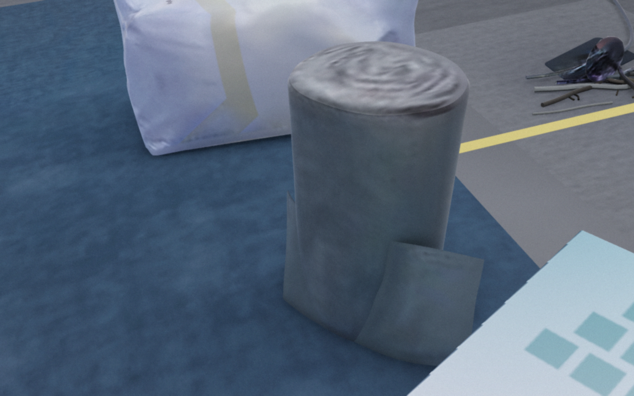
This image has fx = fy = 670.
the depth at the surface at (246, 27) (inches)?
16.5 inches
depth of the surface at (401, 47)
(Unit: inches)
11.5 inches
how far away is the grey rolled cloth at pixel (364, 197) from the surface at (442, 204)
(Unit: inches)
1.4 inches
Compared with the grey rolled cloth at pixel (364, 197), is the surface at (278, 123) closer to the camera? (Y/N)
N
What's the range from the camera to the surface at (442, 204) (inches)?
11.0 inches
